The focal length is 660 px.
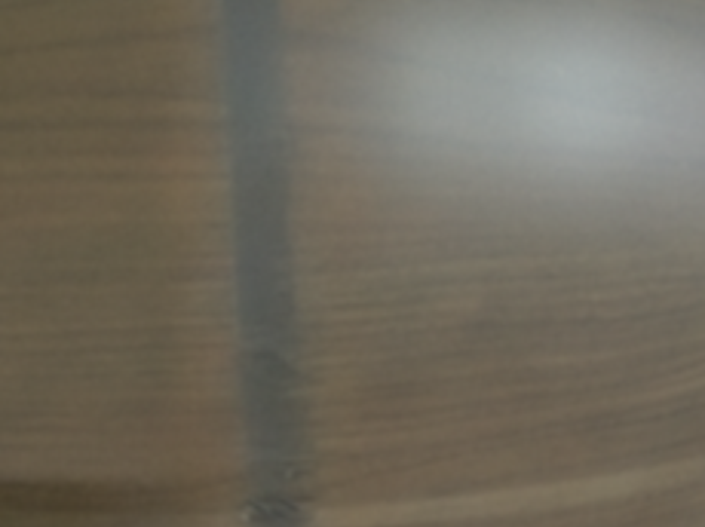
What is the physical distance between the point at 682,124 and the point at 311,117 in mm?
147

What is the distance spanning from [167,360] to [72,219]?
5.8cm

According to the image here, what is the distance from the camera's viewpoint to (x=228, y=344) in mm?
220

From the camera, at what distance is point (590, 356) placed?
0.806 feet

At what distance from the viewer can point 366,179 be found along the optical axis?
21.8 centimetres

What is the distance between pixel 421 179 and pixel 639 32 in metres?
0.106

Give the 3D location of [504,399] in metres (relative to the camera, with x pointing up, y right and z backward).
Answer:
(-0.051, 0.058, -0.242)

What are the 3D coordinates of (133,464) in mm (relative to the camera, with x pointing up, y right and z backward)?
(-74, -79, -222)

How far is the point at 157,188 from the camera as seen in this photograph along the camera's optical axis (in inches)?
8.13

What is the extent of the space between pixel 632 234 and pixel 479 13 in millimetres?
101

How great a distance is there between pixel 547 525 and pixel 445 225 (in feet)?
0.452

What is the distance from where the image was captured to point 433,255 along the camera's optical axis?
0.227 m

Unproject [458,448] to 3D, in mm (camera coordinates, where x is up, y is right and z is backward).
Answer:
(-70, 42, -243)

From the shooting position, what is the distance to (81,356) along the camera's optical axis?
21.2 centimetres

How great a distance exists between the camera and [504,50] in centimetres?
21.8

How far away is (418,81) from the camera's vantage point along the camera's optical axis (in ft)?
0.706

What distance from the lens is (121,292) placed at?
0.690 feet

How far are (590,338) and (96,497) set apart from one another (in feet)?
0.650
